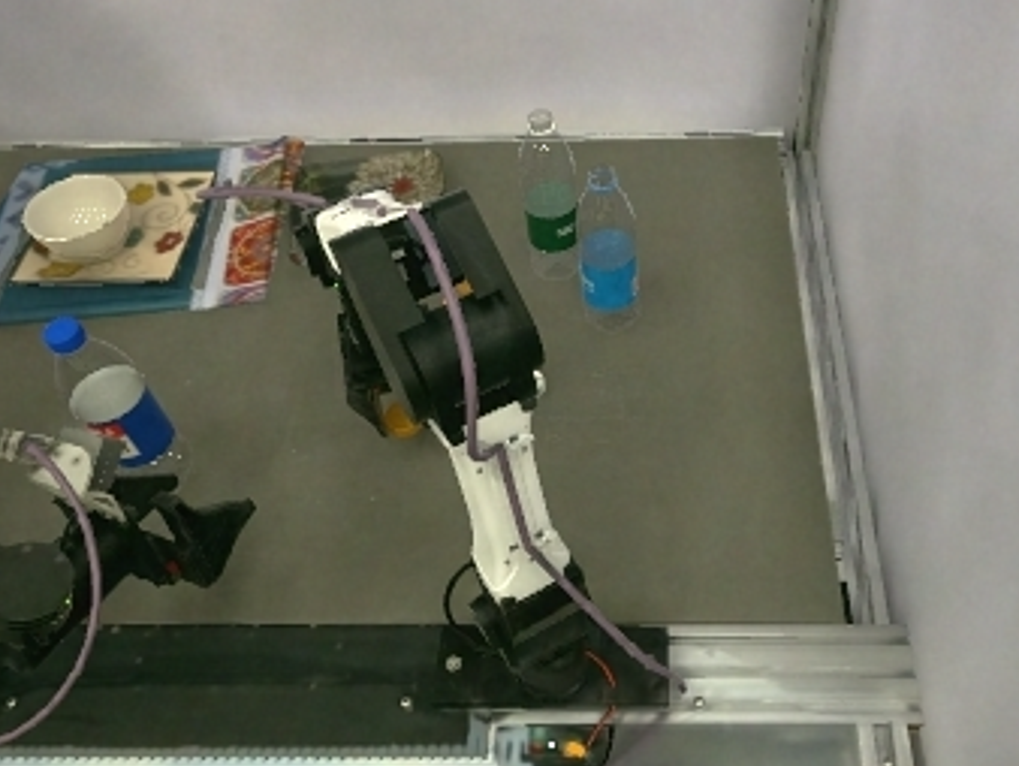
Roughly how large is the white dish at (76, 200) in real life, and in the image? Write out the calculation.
Real size ≈ 12.9 cm
Edges: (24, 215), (129, 215)
Size in pixels = 129 − 24 = 105 px
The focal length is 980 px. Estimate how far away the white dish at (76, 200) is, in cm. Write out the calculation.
Depth = focal length × real size / size in pixels = 980 × 12.9 / 105 = 120.4 cm
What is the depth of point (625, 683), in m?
0.855
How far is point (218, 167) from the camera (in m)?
1.344
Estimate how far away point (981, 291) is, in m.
0.682
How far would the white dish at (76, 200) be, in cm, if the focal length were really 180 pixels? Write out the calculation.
Depth = focal length × real size / size in pixels = 180 × 12.9 / 105 = 22.1 cm
